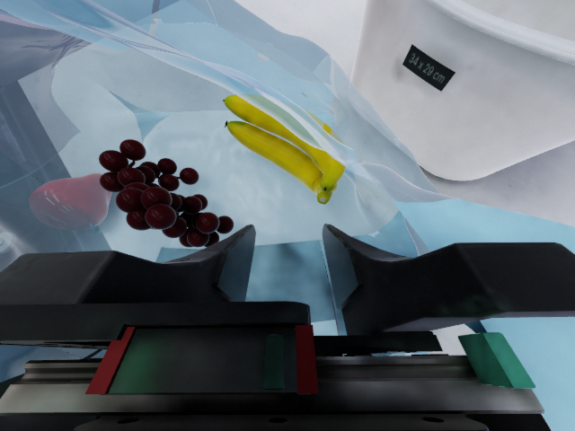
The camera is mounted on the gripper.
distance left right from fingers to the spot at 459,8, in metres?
0.113 m to the right.
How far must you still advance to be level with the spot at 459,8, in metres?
Approx. 0.093 m.
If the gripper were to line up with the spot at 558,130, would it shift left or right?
Right.
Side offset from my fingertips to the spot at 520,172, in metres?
0.304 m to the right.
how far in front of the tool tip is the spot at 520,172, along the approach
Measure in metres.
Approx. 0.100 m.
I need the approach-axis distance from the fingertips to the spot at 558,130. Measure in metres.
Approx. 0.045 m.
